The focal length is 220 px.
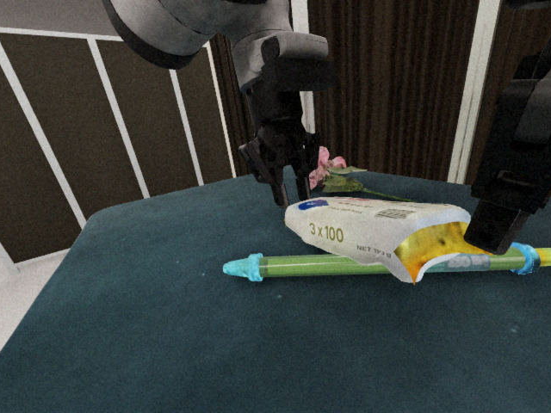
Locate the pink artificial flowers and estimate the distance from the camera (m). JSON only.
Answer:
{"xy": [320, 175], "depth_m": 0.475}

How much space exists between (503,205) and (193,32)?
0.310 m

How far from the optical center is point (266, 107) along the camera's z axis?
0.280 m

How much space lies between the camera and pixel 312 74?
24.6 centimetres

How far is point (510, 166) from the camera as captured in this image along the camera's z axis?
8.6 cm

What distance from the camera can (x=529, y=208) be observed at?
9.1 centimetres

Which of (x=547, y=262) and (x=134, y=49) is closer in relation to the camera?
(x=547, y=262)

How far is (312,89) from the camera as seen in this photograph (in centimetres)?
26.9

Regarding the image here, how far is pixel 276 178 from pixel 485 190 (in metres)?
0.231

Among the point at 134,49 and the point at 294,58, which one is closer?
the point at 294,58

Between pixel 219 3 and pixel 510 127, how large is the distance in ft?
0.834

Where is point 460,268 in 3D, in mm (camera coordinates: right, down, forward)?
(182, 60, 202)

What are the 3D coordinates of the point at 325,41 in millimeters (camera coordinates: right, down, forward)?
(59, -186, 242)

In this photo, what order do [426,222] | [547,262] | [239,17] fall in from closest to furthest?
[426,222] → [547,262] → [239,17]

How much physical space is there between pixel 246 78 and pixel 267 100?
37mm

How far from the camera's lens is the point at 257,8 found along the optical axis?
24.1 cm

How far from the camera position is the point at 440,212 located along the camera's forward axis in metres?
0.168

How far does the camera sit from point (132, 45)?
0.269 metres
